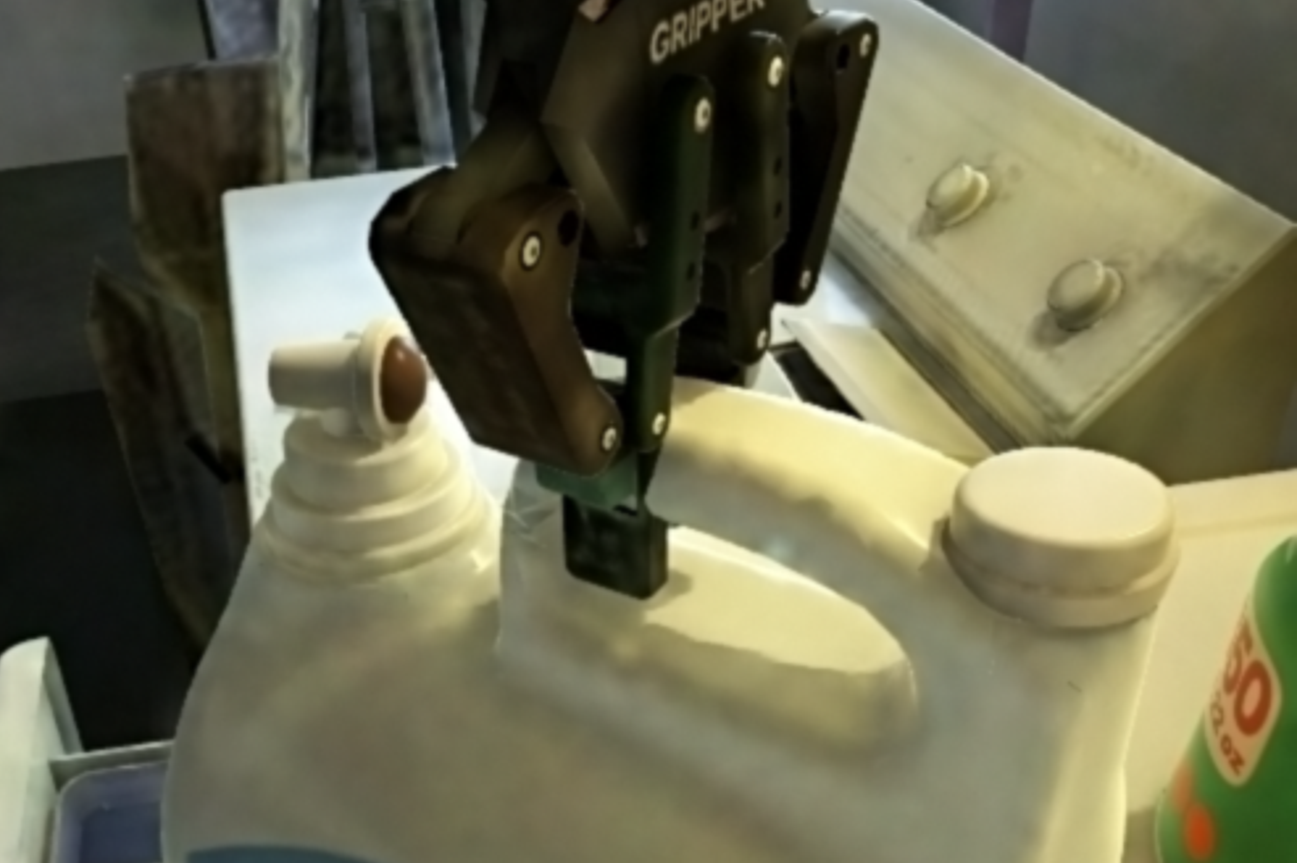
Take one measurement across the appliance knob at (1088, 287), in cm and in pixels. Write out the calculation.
Real size: about 4.4 cm
Endpoints: (1056, 320), (1108, 268)
Apparent size = sqrt((1108 - 1056)^2 + (320 - 268)^2) = 74 px
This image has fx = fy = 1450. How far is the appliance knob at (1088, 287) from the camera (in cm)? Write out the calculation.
Depth = focal length * real size / apparent size = 1450 * 4.4 / 74 = 86.2 cm
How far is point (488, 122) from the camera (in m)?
0.234
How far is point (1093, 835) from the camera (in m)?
0.273
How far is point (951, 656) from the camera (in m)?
0.255
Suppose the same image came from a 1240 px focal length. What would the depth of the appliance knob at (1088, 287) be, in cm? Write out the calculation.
Depth = focal length * real size / apparent size = 1240 * 4.4 / 74 = 73.7 cm
